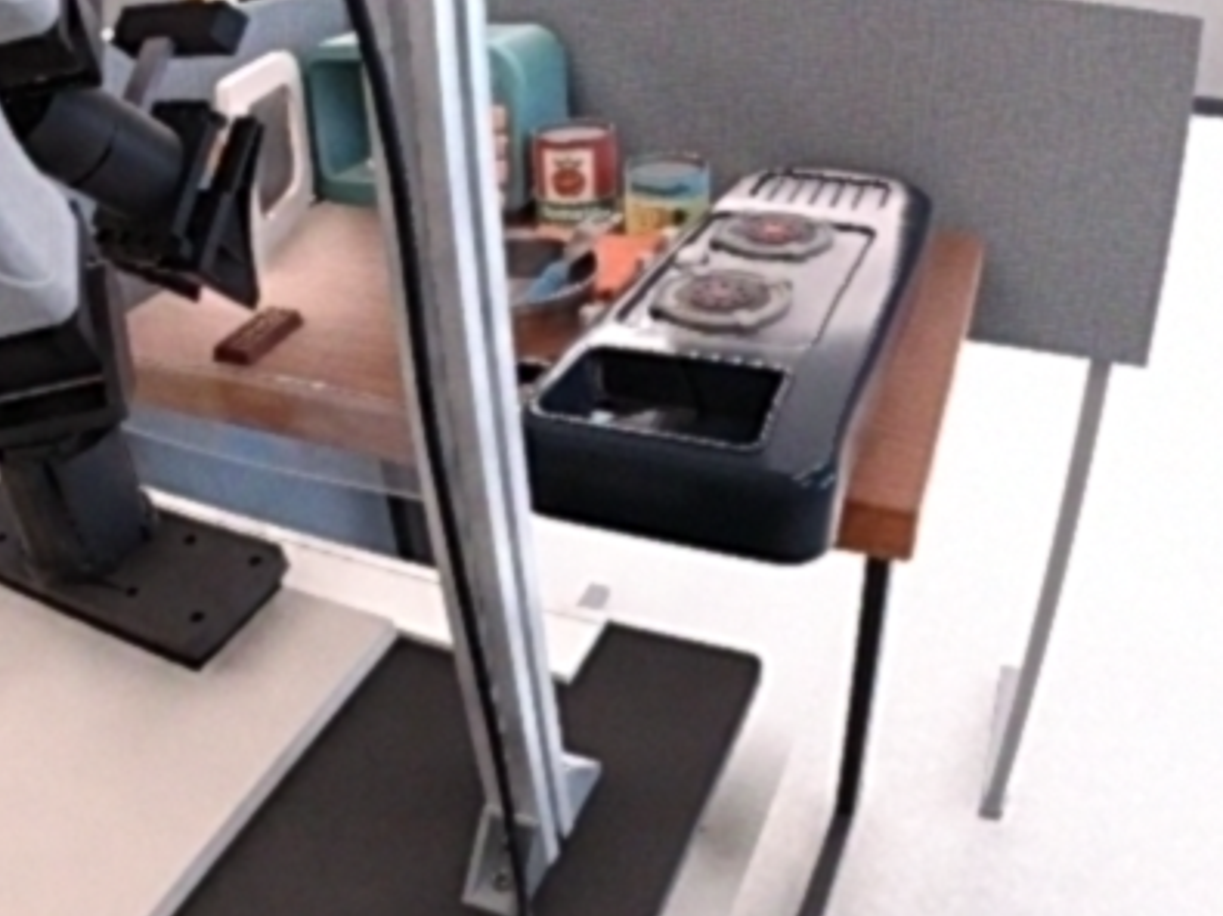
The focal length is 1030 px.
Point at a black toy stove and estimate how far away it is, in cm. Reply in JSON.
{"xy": [803, 326], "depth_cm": 56.7}
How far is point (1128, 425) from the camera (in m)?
1.935
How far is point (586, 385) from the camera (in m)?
0.539
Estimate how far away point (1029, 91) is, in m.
0.751
